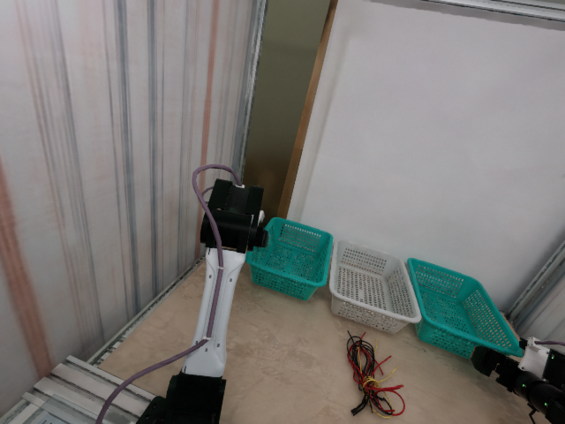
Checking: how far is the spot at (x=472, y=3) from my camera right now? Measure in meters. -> 0.705
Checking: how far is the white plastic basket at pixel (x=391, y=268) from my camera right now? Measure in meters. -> 0.990
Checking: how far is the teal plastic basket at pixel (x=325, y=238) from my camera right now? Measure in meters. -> 1.046
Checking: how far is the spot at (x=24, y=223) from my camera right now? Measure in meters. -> 0.389
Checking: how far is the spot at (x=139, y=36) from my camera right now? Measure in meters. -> 0.479
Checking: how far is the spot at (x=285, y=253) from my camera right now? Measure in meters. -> 1.033
